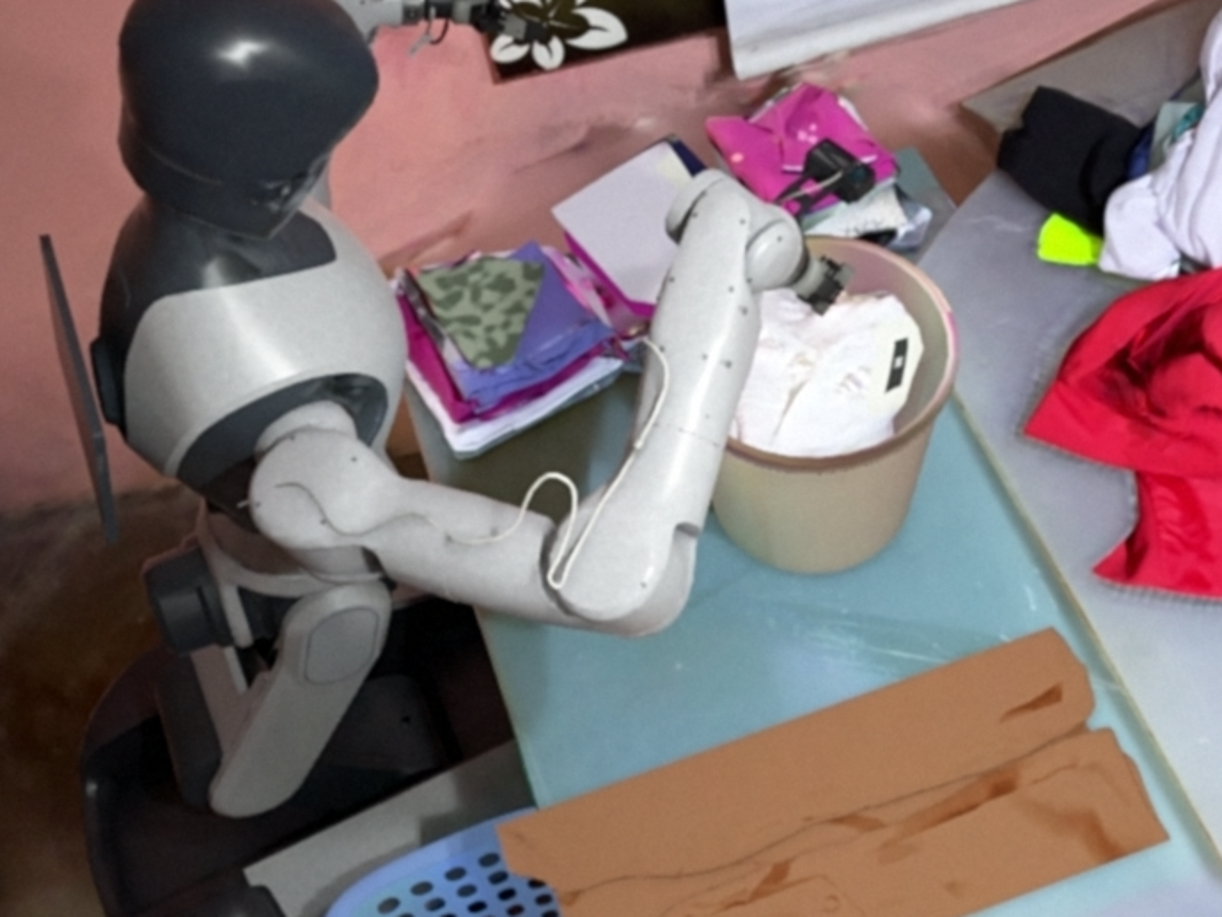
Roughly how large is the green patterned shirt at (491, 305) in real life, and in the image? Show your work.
Physical span ≈ 15.4 cm
Endpoints: (420, 323), (537, 295)
Span in pixels = sqrt((537 - 420)^2 + (323 - 295)^2) = 120 px
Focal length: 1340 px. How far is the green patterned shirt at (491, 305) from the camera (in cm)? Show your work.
Depth = focal length * physical span / span in pixels = 1340 * 15.4 / 120 = 172.0 cm
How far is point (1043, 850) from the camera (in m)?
1.349
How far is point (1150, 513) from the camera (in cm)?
145.4
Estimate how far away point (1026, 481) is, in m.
1.541
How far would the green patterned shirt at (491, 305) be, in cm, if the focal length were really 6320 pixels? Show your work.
Depth = focal length * physical span / span in pixels = 6320 * 15.4 / 120 = 811.1 cm
